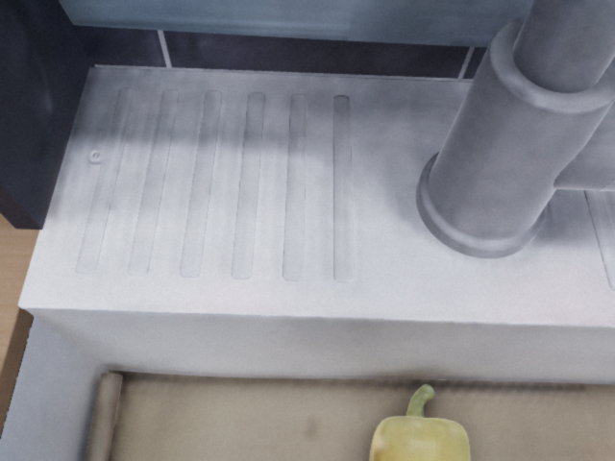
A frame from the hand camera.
- Estimate how far the surface at (550, 332) lies from the surface at (123, 322) in the physical scene.
- 16.0 centimetres
- Report the depth value at the surface at (548, 130).
- 13.9 centimetres
- what depth is the surface at (276, 26) at
- 17.2 centimetres
- What depth does the camera see the surface at (77, 148) at?
- 21.2 centimetres
- Which is the closer of the two, the surface at (9, 100) or the surface at (550, 332)?
- The surface at (9, 100)
